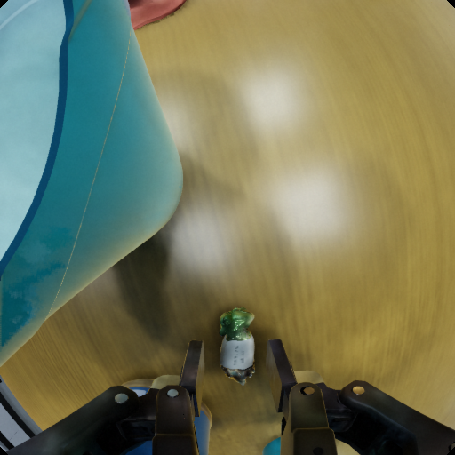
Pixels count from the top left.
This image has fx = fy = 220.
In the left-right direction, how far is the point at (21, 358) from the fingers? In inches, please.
Left by 8.4in
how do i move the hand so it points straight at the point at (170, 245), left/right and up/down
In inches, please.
Left by 1.4in, up by 2.4in
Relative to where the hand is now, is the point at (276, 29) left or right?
Right
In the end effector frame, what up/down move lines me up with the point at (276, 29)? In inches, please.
Up by 8.0in
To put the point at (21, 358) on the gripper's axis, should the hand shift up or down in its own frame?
Down
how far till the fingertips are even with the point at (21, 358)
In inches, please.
About 0.3in
